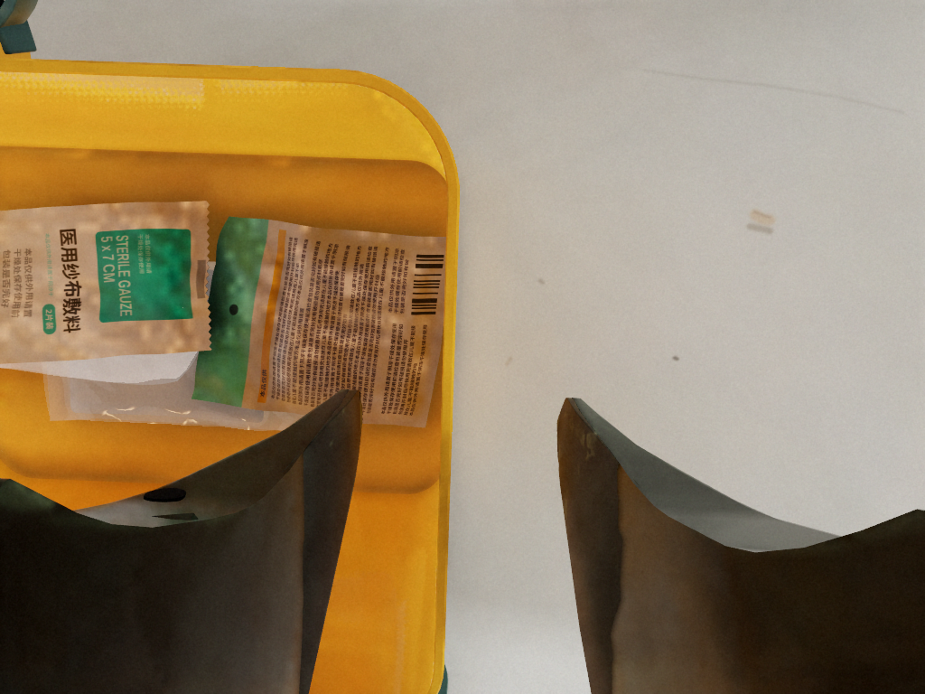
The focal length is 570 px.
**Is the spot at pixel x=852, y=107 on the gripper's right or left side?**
right

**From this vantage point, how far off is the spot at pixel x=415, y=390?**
about 9.4in

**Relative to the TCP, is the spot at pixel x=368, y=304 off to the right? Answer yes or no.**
no

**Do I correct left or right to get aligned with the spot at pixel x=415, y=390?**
left

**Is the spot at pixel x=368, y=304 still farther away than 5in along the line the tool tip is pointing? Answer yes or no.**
no

